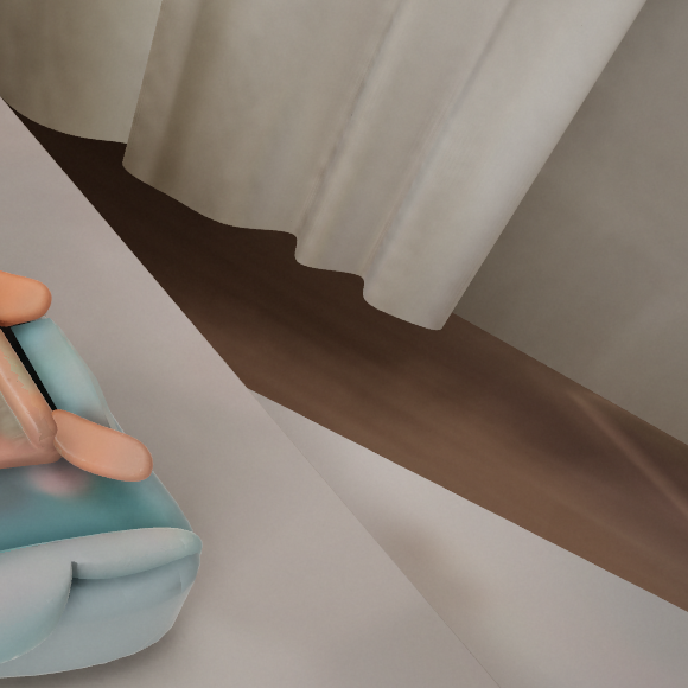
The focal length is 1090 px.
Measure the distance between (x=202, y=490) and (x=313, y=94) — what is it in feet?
2.359

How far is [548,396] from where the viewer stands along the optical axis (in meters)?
1.610

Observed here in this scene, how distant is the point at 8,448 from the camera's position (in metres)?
0.413

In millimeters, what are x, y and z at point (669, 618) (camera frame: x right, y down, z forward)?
(182, 153, 605)

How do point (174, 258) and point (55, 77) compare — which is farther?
point (174, 258)

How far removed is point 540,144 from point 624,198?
0.385 metres

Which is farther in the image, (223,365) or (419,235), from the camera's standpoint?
(419,235)

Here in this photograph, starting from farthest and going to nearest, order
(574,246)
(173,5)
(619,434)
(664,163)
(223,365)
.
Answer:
(619,434) > (574,246) > (664,163) > (173,5) > (223,365)

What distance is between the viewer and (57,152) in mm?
1589

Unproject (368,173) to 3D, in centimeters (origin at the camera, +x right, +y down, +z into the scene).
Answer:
(2.6, -18.5, 118.6)

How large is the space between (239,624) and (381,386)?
1033 mm

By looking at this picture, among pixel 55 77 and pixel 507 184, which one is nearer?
pixel 507 184

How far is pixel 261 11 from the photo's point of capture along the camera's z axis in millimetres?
1087

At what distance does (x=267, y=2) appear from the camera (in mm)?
1079

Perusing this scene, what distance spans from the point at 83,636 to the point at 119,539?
0.141 ft

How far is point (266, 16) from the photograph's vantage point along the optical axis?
42.86 inches

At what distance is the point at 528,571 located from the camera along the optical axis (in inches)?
23.32

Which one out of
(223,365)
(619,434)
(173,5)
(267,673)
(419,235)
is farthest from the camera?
(619,434)

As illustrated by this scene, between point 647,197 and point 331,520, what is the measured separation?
1.006 m

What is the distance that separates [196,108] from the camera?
3.910 ft

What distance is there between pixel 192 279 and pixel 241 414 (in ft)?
3.211

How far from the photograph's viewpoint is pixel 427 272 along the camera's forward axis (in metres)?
1.227

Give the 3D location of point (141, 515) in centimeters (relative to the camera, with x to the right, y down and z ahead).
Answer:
(-7.9, 6.7, 42.3)
